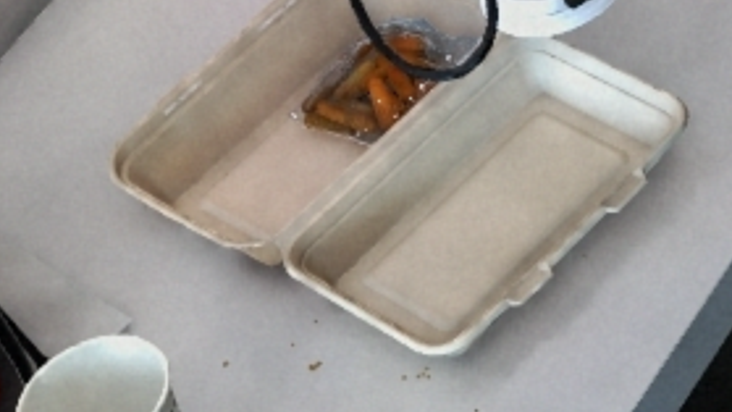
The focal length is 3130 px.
Prompt: Who's closer to the camera, pixel (250, 171) or pixel (381, 43)?
Response: pixel (381, 43)

Prompt: What's the 3D distance pixel (557, 17) to the beige clamshell food container near (463, 208), in m?
Response: 0.13

Prompt: i need the depth for the beige clamshell food container near (463, 208)
In m, please.
Response: 1.87

Prompt: Determine whether pixel (405, 255) is positioned at a distance of less than 1 m from the camera.
Response: no

Prompt: Estimate how far from the lens pixel (628, 9) is. In m, please.
Response: 1.98

Prompt: Estimate the true distance between pixel (405, 255) and pixel (30, 347). In m, please.
Response: 0.24

Prompt: Tell me how far into the scene pixel (30, 347) sits, measured from the camera. In m, please.
Response: 1.91

Prompt: dist pixel (381, 43) to pixel (250, 171), in m?
Response: 0.28

